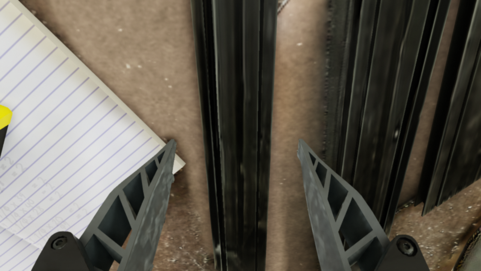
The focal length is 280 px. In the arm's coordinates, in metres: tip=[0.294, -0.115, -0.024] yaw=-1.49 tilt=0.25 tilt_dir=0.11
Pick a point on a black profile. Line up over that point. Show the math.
Black profile: at (240, 164)
Where the gripper would land: (238, 122)
Offset right in the image ~ 0.001 m
Offset up in the image ~ -0.032 m
Image right, in the arm's axes = (cos(yaw), sin(yaw)) = (cos(-1.49), sin(-1.49)) = (0.081, -0.997)
Image up, in the arm's axes = (-sin(yaw), cos(yaw)) = (0.997, 0.081)
Move = offset right * image right + offset up * image up = 0.001 * (0.081, -0.997) + (-0.032) * (0.997, 0.081) = (-0.032, -0.004) m
New position = tip + move = (0.294, -0.115) + (-0.032, -0.004) = (0.262, -0.119) m
Distance to move = sqrt((-0.032)**2 + (-0.004)**2) = 0.032 m
Lined up before the move (within 0.02 m)? 0.032 >= 0.02, so no
